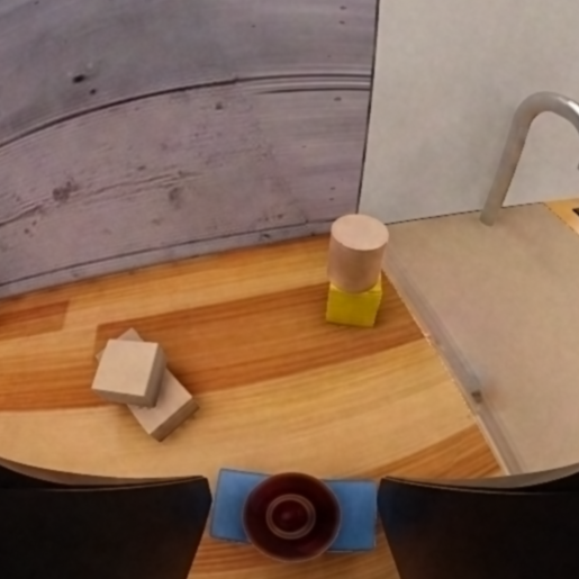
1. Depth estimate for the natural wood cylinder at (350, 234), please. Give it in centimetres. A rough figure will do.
14
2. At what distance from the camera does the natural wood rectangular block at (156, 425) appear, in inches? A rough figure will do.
5
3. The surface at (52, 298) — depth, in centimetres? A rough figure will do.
19
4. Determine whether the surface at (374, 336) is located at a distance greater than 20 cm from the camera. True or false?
false
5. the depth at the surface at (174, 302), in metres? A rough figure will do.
0.19
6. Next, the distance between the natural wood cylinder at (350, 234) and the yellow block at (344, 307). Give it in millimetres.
43
